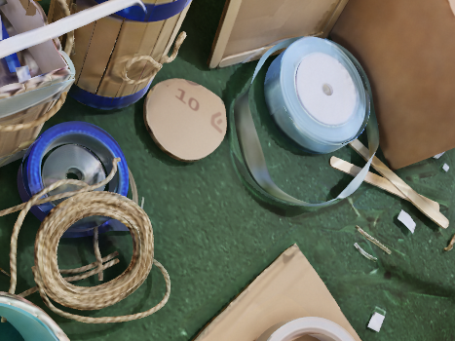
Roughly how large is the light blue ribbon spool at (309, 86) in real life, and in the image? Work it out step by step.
Real size ≈ 8.5 cm
Endpoints: (285, 49), (347, 143)
Apparent size = √((347 − 285)² + (143 − 49)²) = 113 px
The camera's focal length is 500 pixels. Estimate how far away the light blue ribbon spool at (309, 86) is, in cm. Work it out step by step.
Depth = focal length × real size / apparent size = 500 × 8.5 / 113 = 37.6 cm
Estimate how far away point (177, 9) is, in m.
0.240
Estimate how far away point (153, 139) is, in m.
0.332
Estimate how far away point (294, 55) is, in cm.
37.2
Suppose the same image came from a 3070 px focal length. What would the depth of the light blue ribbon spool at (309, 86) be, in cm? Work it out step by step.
Depth = focal length × real size / apparent size = 3070 × 8.5 / 113 = 230.9 cm
